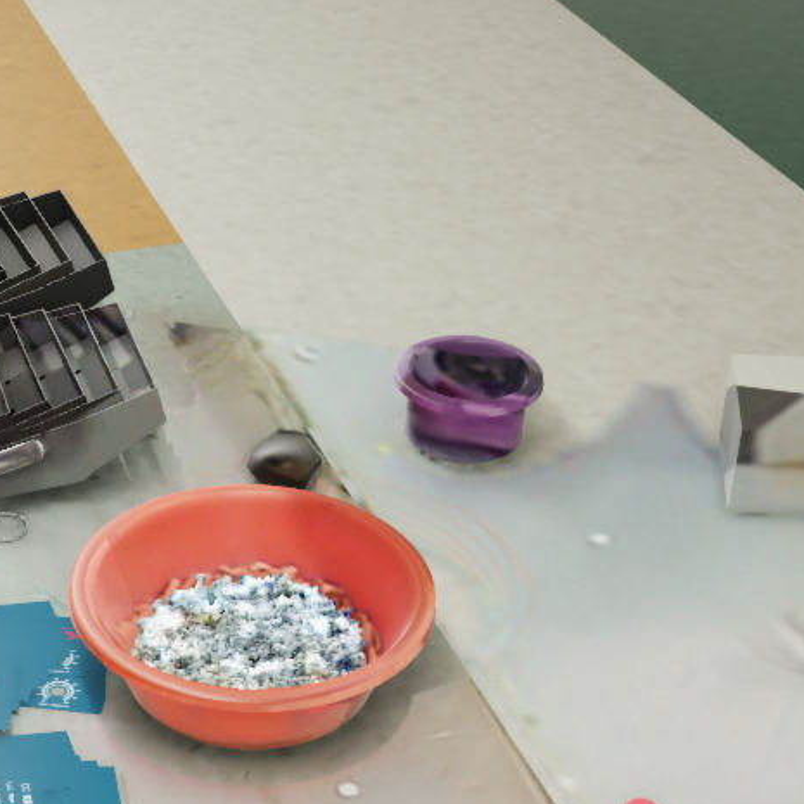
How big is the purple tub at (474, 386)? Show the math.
Physical span ≈ 9.7 cm
Edge pixels: (406, 400), (536, 400)
Span in the image = 536 − 406 = 130 px
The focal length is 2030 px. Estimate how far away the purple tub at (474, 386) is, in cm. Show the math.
Depth = focal length × physical span ÷ span in the image = 2030 × 9.7 ÷ 130 = 151.5 cm
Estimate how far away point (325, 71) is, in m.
2.177
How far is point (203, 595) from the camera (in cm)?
132.8
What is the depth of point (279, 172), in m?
1.959
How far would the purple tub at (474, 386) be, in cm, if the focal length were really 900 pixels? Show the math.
Depth = focal length × physical span ÷ span in the image = 900 × 9.7 ÷ 130 = 67.2 cm
